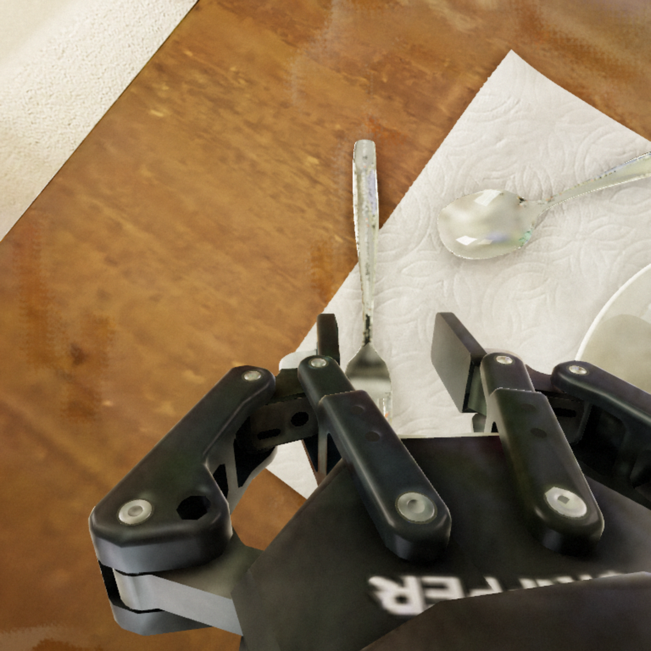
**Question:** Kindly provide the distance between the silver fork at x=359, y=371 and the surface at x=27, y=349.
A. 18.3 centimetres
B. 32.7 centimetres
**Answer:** A

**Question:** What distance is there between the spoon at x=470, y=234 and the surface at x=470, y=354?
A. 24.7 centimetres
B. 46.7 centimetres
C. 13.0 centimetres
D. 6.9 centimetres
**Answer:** C

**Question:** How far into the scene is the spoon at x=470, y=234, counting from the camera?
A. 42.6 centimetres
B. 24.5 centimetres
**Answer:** B

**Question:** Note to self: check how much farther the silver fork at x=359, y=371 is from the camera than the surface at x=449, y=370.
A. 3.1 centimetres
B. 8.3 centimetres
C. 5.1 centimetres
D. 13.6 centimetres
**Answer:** B

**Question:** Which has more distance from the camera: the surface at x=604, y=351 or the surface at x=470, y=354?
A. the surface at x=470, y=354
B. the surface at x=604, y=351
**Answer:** B

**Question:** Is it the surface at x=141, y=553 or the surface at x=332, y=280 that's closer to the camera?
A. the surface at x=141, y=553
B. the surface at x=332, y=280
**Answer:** A

